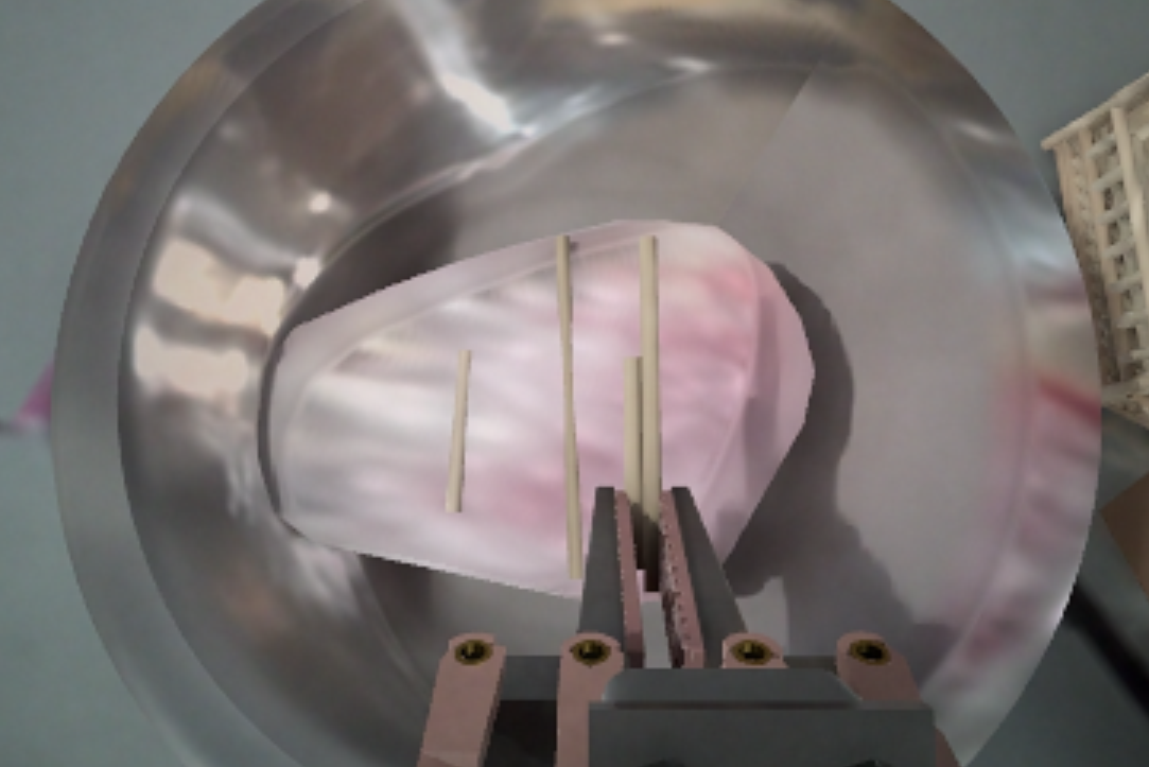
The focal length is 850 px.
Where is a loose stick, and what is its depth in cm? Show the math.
Pixel: (647, 291)
Opposite edges: (648, 236), (653, 591)
Apparent span = √((653 − 648)² + (591 − 236)²) = 355 px
True span ≈ 8.2 cm
Distance from the camera = focal length × true span / apparent span = 850 × 8.2 / 355 = 19.6 cm
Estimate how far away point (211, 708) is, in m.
0.205
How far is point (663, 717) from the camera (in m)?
0.067
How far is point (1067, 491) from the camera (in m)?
0.215
